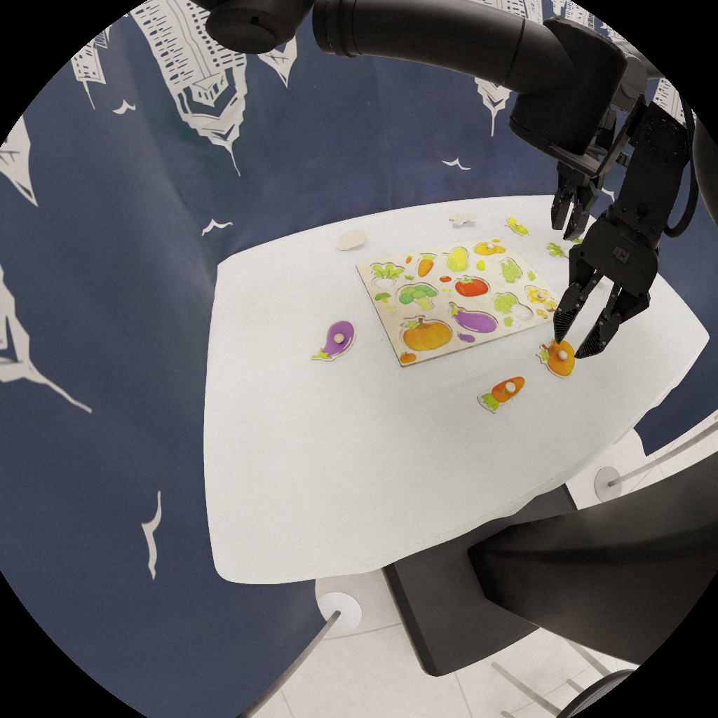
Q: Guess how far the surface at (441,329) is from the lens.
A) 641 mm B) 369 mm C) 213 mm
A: B)
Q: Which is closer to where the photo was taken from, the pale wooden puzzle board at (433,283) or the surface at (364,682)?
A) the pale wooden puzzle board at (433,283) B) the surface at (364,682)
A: A)
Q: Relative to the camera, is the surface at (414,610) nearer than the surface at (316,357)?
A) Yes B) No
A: B)
